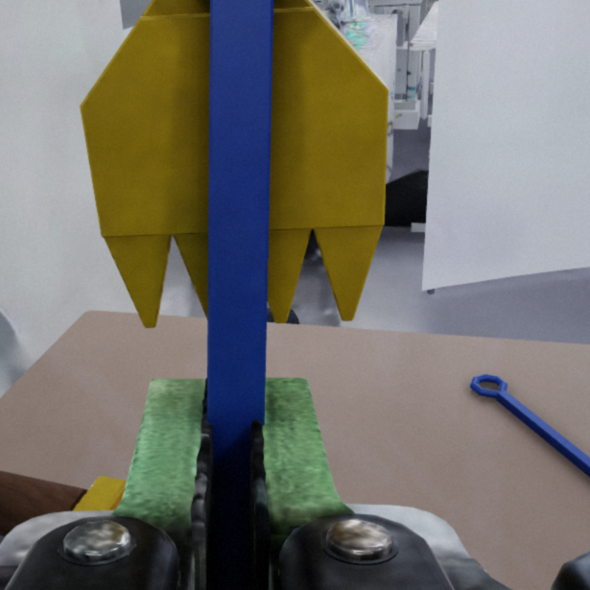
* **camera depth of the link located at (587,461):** 44.3 cm.
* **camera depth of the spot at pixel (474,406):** 50.4 cm.
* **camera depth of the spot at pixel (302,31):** 9.0 cm.
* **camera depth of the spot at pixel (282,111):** 9.4 cm.
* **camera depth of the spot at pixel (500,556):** 38.9 cm.
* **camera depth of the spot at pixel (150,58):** 9.0 cm.
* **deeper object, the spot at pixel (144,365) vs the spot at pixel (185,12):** The spot at pixel (144,365).
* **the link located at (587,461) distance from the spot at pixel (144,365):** 30.0 cm.
